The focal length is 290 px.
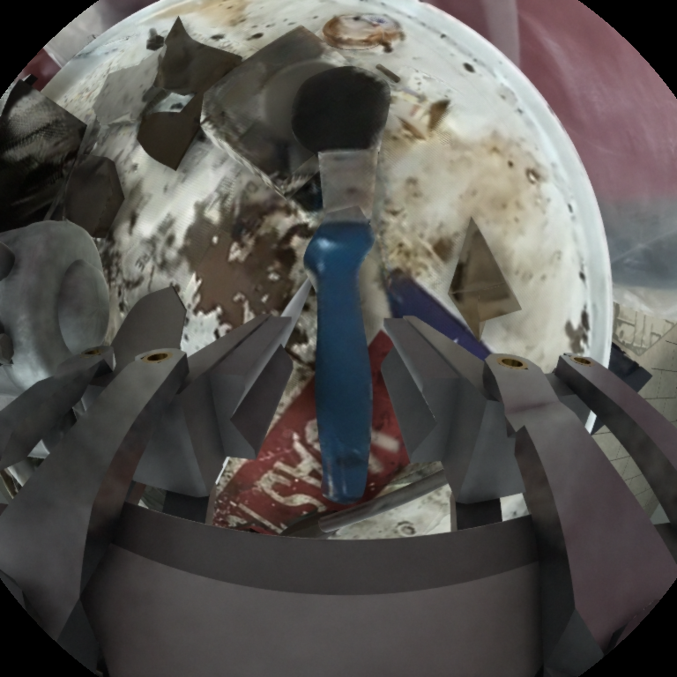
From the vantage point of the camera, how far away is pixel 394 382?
0.089m

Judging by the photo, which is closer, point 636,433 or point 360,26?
point 636,433

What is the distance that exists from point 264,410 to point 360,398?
5.1 cm

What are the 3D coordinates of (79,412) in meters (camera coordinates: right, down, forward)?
(-0.123, 0.035, 0.093)

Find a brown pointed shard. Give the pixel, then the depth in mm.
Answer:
(486, 276), 109 mm

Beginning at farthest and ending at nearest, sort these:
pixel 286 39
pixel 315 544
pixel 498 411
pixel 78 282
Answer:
pixel 286 39 → pixel 78 282 → pixel 498 411 → pixel 315 544

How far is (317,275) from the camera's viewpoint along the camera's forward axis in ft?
0.344

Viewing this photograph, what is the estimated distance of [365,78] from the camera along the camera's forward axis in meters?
0.095

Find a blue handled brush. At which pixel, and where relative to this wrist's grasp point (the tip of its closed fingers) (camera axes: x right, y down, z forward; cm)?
(345, 124), offset (0.3, -9.1, -1.3)

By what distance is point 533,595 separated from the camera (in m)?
0.011

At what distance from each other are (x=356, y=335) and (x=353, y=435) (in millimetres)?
43

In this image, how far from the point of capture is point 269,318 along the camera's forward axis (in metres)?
0.102

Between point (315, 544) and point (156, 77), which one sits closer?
point (315, 544)

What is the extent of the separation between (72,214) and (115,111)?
0.082 m

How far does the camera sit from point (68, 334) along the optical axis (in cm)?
7.0

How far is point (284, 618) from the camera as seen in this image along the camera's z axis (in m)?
0.012

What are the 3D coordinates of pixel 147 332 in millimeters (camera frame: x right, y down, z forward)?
(-96, -3, 122)

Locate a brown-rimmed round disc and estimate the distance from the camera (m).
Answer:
[342,35], 0.103 m

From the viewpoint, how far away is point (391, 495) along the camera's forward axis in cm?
12.1

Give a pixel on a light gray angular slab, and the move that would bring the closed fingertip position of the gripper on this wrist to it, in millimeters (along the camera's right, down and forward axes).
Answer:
(136, 94), offset (-138, -168, -1)

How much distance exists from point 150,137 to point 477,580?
0.684ft

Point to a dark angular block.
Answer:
(89, 204)
